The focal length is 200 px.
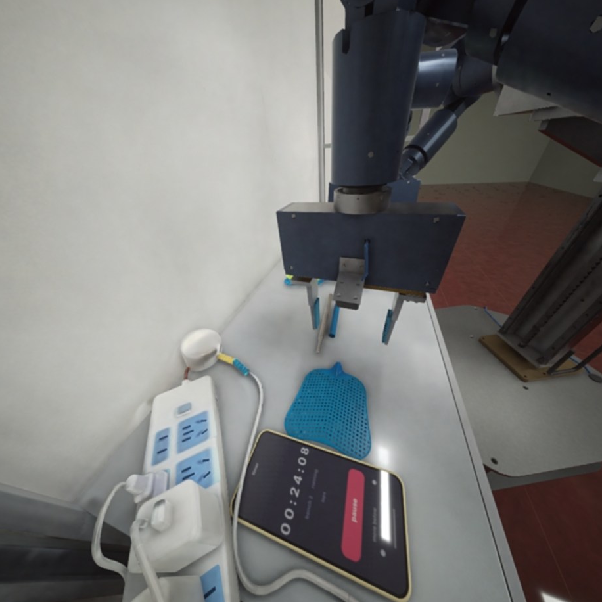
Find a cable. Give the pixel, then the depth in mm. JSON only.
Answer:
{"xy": [307, 576], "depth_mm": 170}

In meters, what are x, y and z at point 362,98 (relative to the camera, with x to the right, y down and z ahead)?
(0.039, -0.131, 0.121)

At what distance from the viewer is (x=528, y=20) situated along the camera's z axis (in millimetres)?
83

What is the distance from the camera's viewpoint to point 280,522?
193 mm

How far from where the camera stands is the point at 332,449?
240 millimetres

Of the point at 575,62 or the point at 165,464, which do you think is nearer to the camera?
the point at 575,62

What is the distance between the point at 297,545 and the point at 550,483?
1.118 meters

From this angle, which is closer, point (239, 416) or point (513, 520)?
point (239, 416)

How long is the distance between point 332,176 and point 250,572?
0.343 m

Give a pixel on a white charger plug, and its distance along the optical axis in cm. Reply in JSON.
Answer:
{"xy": [188, 507], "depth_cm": 14.5}

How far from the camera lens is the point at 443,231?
0.156 metres

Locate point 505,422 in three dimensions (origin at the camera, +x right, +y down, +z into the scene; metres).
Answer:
(0.527, 0.310, 0.523)

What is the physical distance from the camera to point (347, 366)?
32.3 cm

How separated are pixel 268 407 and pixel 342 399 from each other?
10.4 centimetres

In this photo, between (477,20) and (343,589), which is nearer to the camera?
(477,20)

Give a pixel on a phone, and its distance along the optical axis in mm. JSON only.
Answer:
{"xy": [339, 521], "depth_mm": 190}

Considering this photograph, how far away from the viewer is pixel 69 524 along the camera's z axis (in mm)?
203

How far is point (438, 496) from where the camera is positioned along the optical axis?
0.669 feet

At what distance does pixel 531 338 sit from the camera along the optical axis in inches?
23.44

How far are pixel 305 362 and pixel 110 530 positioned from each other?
291 millimetres
